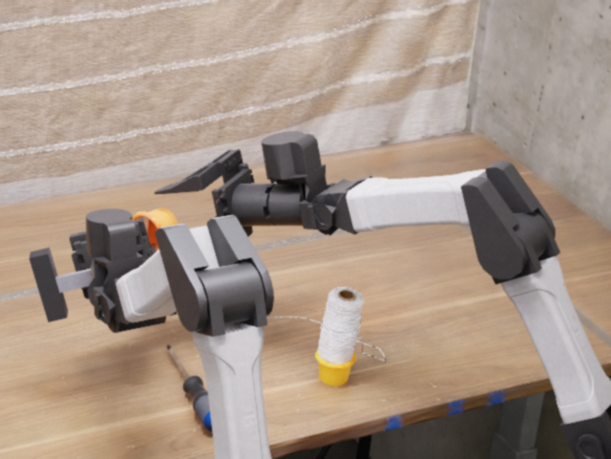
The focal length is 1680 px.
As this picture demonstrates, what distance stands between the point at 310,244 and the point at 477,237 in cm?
69.7

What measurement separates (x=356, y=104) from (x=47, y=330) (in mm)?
829

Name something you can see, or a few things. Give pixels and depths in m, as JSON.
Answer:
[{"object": "yellow stacking cup", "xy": [331, 372], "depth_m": 2.314}]

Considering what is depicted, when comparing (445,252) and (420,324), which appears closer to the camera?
(420,324)

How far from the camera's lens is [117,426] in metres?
2.200

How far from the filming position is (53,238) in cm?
262.1

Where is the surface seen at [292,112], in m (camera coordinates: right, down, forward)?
(-0.022, -0.203, 2.909)

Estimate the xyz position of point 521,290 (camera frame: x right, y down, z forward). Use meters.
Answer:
(0.261, 0.073, 2.023)

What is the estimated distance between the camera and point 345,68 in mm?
2932

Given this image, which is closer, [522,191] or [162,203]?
[522,191]

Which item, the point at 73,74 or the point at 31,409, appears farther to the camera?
the point at 73,74

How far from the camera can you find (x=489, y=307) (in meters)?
2.560

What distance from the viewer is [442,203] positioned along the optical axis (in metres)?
2.050

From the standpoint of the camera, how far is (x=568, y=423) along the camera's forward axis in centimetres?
205.4

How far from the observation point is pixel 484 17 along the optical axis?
120.49 inches

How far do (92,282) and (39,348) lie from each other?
0.317 m

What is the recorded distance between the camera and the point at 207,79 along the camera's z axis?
2.784 m

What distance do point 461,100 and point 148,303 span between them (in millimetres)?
1274
